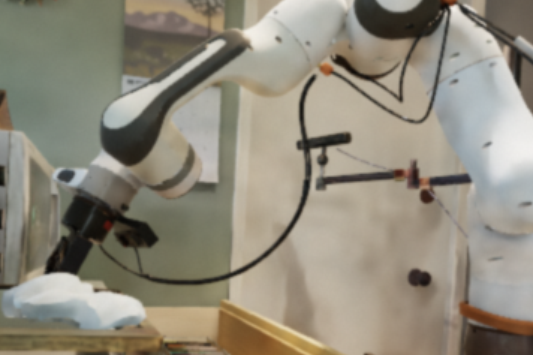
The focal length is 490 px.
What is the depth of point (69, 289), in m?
0.432
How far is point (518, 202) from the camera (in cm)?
60.9
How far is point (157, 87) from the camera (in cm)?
67.3
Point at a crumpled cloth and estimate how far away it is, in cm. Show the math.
Pixel: (93, 309)
Endpoints: (3, 293), (143, 308)
Apparent size = sqrt((143 - 3)^2 + (308 - 293)^2) = 141 px
Actual size: about 12.5 cm
Distance = focal length * actual size / apparent size = 490 * 12.5 / 141 = 43.4 cm
